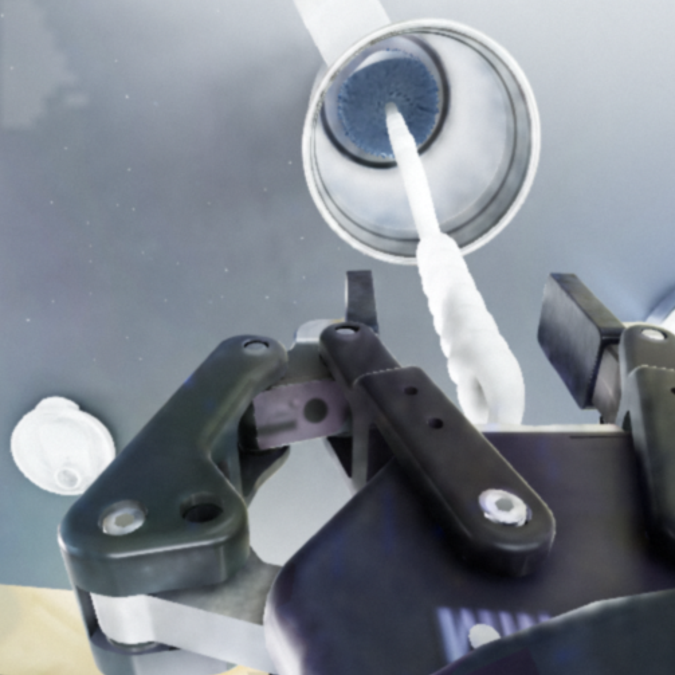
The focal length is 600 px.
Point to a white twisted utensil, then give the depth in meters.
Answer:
(491, 393), 0.128 meters

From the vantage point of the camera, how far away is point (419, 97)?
339 mm

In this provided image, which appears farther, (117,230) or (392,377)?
(117,230)

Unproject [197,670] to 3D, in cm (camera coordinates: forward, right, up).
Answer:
(8.6, -2.0, -4.7)

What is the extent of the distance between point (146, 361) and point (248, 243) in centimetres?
13.8

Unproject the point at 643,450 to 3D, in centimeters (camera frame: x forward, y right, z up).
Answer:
(8.8, 4.5, -1.6)

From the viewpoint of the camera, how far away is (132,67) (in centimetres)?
41.2

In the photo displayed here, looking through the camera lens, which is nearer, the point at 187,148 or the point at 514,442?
the point at 514,442

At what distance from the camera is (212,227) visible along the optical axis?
18.06 inches

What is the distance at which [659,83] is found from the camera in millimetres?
413

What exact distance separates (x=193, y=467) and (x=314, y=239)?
387 mm

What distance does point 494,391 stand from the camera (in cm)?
12.8

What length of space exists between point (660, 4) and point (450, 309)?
358 mm

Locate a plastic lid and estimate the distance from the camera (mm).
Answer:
(77,454), 537 mm

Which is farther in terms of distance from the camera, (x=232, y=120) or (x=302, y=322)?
(x=302, y=322)

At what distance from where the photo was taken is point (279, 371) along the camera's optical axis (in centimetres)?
11.6

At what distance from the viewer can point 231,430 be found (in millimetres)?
102

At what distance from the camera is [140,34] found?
1.322 feet
